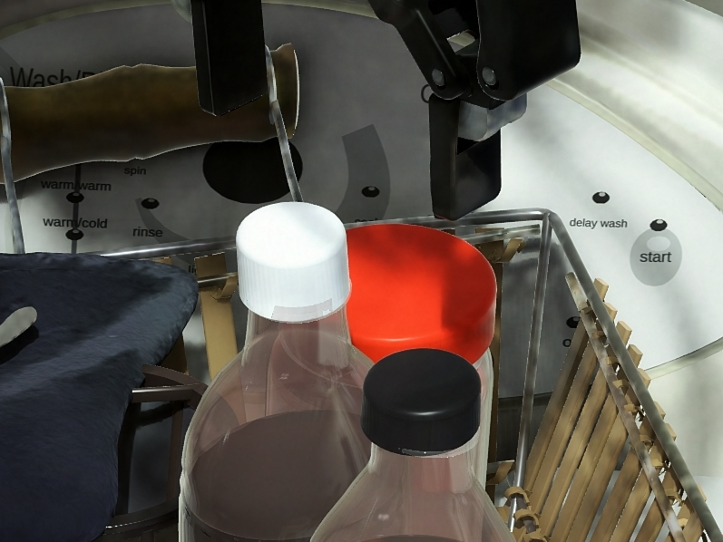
whether the spot at pixel (417,411) is farther from the viewer than the brown basket at (566,537)
No

Tell which is farther away: the spot at pixel (568,26) or the silver utensil at (23,315).
silver utensil at (23,315)

How far away does the spot at pixel (378,308) sit from the point where this was shot? (Unit: centimeters)
101.9

Depth estimate for the spot at pixel (110,277), please. (Unit: centimeters)
109.5

Could you tell me how far apart the spot at pixel (417,411) and the brown basket at (566,537) really are? (Unit: centimeters)
25.9

Give me the depth of the spot at pixel (494,448). (Unit: centimeters)
114.5

